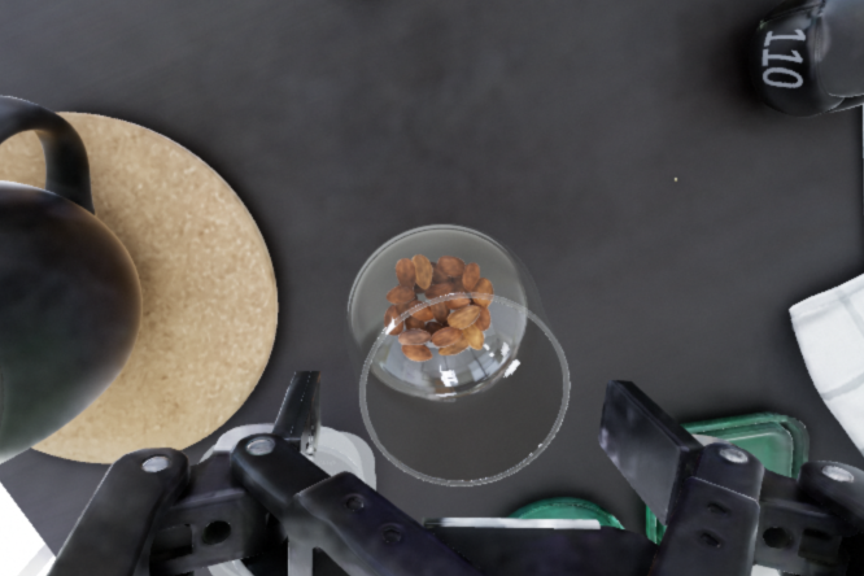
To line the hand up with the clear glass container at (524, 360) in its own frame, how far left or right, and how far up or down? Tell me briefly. The gripper should go 1.7 in right and 0.9 in down.
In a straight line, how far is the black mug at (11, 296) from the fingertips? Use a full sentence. The gap between the jaw tips and the black mug at (11, 296) is about 5.6 in.
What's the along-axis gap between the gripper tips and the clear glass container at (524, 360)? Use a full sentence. Projected onto the approach axis, the distance from the fingertips to the clear glass container at (524, 360) comes to 2.8 in.
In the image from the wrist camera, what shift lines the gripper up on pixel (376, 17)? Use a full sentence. To center pixel (376, 17) on the tool axis, the gripper moves 0.9 in left and 5.3 in up.
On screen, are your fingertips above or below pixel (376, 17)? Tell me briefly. In the shot, the fingertips are below pixel (376, 17).
